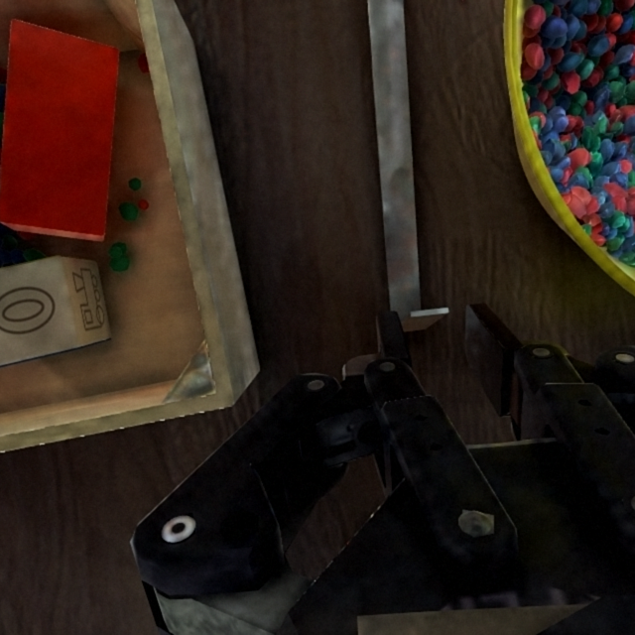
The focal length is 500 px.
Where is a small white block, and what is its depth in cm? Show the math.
Position in the image: (53, 308)
Endpoints: (30, 260), (51, 355)
Apparent size = √((51 − 30)² + (355 − 260)²) = 97 px
True size ≈ 3.0 cm
Distance from the camera = focal length × true size / apparent size = 500 × 3.0 / 97 = 15.5 cm
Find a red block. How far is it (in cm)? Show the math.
Position in the image: (72, 162)
Endpoints: (49, 235), (65, 33)
Apparent size = √((65 − 49)² + (235 − 33)²) = 203 px
True size ≈ 6.1 cm
Distance from the camera = focal length × true size / apparent size = 500 × 6.1 / 203 = 15.0 cm
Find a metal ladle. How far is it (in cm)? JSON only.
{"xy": [396, 244], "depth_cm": 19.3}
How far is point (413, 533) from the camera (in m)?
0.08
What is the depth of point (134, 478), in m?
0.20
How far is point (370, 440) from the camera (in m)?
0.12
